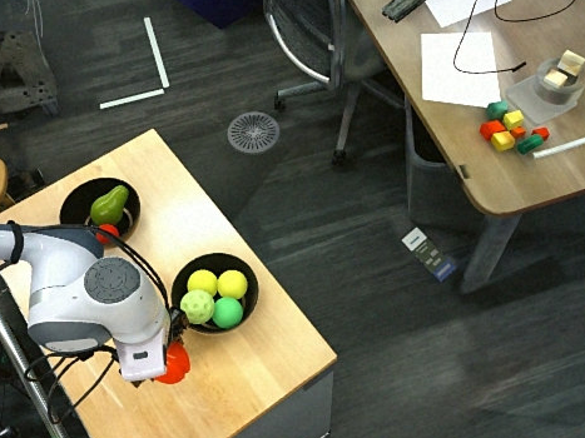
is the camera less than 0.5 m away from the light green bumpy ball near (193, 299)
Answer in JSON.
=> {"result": false}
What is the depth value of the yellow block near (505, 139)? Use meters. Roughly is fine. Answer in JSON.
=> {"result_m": 1.6}
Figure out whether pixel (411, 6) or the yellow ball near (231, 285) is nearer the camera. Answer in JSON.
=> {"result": "yellow ball near (231, 285)"}
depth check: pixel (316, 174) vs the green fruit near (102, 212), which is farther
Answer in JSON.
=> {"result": "pixel (316, 174)"}
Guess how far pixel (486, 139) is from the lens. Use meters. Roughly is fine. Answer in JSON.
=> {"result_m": 1.6}
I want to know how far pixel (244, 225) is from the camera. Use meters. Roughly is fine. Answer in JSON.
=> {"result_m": 2.4}
